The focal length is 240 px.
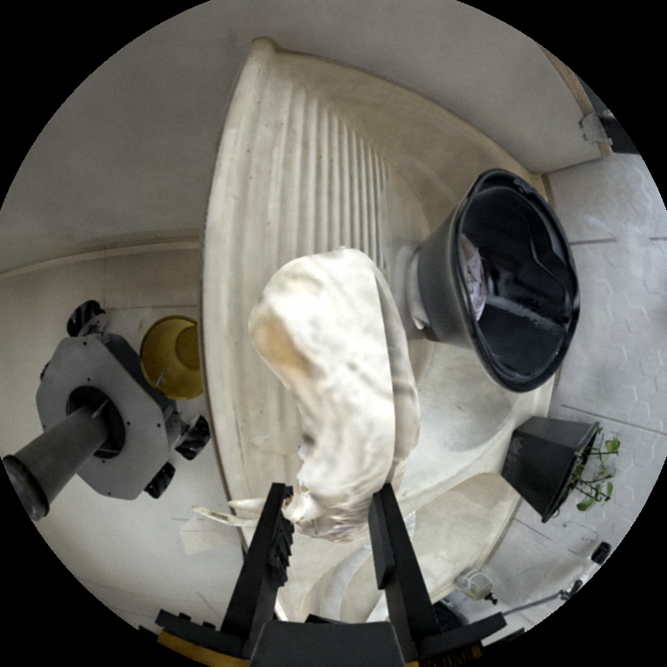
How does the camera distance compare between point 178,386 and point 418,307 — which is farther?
point 178,386

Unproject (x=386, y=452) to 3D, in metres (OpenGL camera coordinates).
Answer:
(0.022, -0.050, -0.092)

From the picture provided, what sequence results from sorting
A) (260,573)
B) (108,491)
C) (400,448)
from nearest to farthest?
(260,573)
(400,448)
(108,491)

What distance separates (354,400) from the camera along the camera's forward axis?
0.291ft

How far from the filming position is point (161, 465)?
21.97 inches

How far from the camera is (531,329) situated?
29.0 cm

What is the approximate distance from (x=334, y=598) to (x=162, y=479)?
78.4cm

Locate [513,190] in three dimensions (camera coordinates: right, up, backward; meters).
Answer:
(0.226, 0.179, -0.211)

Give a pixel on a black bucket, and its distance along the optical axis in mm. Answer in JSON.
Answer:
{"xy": [507, 227], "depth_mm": 285}

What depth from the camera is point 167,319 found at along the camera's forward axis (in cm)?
58.5

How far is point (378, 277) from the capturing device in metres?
0.104

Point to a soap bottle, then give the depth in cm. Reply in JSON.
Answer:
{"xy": [468, 576], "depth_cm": 34.8}

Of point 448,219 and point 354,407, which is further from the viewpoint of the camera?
point 448,219

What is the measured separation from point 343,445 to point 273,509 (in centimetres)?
4.3

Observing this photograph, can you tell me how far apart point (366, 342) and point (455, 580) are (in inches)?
31.16

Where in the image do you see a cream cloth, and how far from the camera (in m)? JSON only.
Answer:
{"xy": [341, 379], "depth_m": 0.089}

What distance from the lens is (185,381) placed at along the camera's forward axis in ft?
2.386

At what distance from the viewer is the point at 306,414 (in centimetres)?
9.5

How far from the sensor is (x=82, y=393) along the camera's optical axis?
0.447 m

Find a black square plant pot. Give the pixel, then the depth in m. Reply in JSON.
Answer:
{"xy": [528, 465], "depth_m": 0.261}

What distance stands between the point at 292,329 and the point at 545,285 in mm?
405
